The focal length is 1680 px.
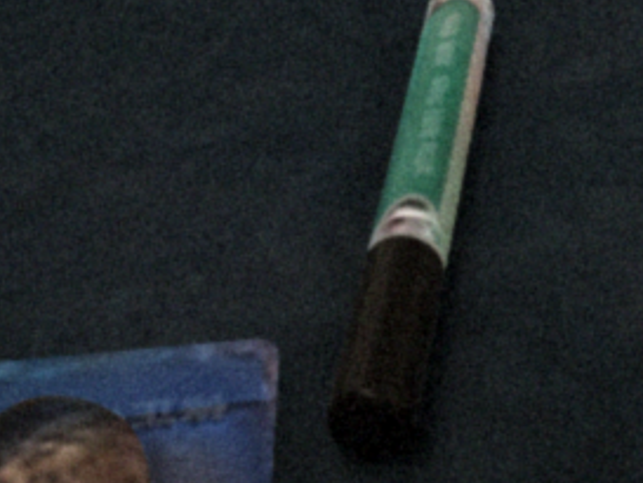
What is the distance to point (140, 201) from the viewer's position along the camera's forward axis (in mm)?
367

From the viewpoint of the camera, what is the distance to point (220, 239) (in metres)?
0.35

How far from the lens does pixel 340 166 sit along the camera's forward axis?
1.214 ft

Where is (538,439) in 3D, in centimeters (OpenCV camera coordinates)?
(3.8, 3.5, 29.8)

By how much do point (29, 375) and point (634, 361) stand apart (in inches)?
4.49

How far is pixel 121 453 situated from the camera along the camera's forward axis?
0.940 ft

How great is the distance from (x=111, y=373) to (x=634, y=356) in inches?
3.87

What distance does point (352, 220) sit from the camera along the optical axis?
35.4cm

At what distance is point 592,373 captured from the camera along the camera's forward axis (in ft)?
1.01

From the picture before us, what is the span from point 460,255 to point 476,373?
0.117 feet

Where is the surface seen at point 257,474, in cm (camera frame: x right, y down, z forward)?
(-1.1, 4.1, 29.5)

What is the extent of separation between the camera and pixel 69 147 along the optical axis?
0.39 m

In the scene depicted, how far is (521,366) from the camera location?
0.31 m

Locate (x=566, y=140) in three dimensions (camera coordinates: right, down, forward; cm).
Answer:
(5.4, -2.2, 36.9)

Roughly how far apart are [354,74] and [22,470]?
151 mm

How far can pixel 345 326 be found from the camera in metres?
0.33
